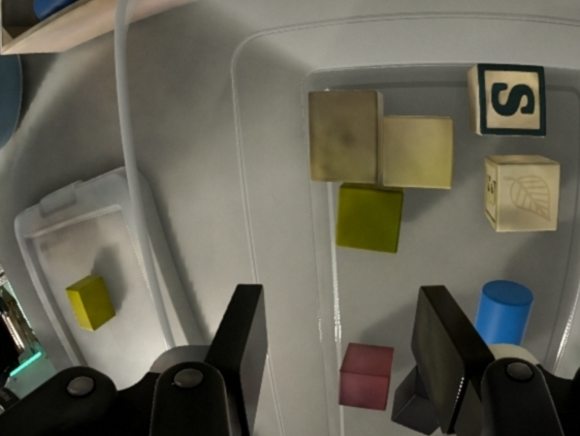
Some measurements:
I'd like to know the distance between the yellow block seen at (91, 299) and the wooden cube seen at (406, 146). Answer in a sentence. It comes to 0.257 meters.
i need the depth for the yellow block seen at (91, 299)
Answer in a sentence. It's roughly 0.257 meters from the lens.
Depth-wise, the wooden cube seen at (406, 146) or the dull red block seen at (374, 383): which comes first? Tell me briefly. Closer: the wooden cube
